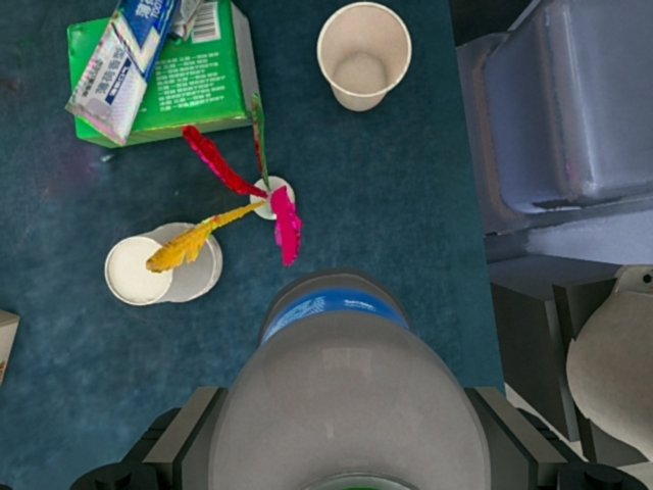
Next: the spot at pixel (298, 161) or the spot at pixel (201, 39), which is closer to the camera? spot at pixel (201, 39)
Where along the depth axis is the colourful decoration located at (272, 203), counting from the camera in mm? Just the number. 388
How far does the camera sit from the spot at pixel (476, 278) in mm? Just the number. 446
the depth at the spot at pixel (581, 417) in mm? Just the number. 440
How far is the spot at pixel (9, 464) from where the picture was taken in mm? Just the number. 464
